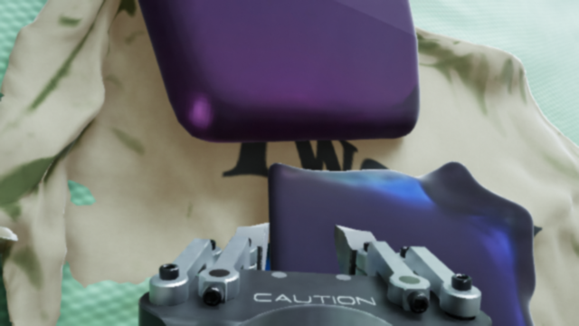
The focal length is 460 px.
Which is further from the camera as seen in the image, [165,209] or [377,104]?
[377,104]

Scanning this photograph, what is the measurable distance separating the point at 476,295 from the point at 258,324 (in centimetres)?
5.9

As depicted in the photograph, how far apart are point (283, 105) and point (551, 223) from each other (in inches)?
12.66

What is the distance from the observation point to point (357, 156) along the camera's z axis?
1.161ft

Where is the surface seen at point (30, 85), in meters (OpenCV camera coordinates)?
(-0.130, -0.039, 0.229)

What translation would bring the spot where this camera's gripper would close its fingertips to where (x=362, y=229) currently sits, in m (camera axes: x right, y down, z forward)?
(0.040, 0.007, 0.051)

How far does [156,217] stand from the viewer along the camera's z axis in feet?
0.86

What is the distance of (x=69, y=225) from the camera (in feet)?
0.78

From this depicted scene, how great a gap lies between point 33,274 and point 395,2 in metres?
0.31

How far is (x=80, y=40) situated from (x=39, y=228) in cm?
10.3

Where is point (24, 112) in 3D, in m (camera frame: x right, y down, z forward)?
(-0.127, -0.024, 0.220)

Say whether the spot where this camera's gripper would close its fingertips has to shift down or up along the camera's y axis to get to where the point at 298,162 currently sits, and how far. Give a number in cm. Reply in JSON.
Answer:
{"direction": "up", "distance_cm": 3.5}

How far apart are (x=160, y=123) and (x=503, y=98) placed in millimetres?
367

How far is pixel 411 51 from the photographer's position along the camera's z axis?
0.36 m

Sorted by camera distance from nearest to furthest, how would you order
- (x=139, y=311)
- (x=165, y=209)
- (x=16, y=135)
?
1. (x=139, y=311)
2. (x=16, y=135)
3. (x=165, y=209)

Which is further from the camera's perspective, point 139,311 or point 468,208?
point 468,208

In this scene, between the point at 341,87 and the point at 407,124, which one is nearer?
the point at 341,87

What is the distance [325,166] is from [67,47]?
182 mm

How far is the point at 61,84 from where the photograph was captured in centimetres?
24.1

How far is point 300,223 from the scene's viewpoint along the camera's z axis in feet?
0.88

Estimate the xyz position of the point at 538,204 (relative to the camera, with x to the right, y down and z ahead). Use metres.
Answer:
(0.237, 0.039, 0.435)

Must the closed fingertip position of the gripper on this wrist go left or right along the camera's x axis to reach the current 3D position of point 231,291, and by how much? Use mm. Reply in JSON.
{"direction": "left", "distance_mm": 22}

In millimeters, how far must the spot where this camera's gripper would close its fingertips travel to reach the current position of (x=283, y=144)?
96

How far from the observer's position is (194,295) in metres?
0.12

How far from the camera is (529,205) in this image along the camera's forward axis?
430mm

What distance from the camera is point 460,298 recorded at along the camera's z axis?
116mm

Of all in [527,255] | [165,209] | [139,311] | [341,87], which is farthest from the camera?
[527,255]
